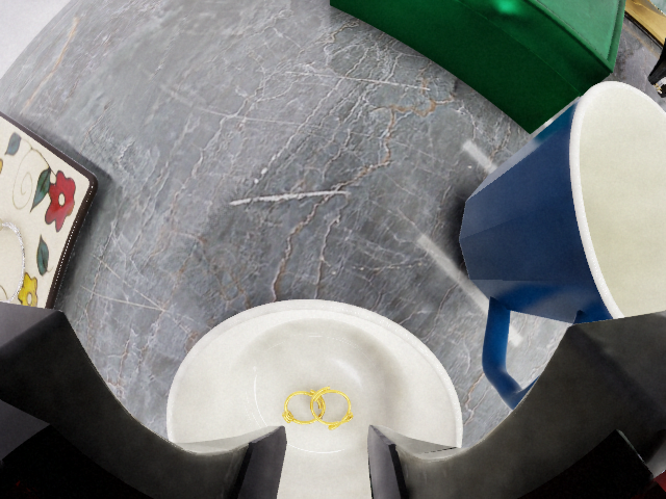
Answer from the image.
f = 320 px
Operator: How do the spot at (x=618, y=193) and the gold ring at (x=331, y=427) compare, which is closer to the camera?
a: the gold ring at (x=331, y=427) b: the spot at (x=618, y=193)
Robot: b
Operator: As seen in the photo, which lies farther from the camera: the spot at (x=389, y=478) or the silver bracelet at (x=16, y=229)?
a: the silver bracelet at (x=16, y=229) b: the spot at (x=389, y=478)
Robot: a
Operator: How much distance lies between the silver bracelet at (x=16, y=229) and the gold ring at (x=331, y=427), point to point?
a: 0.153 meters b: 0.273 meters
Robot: b
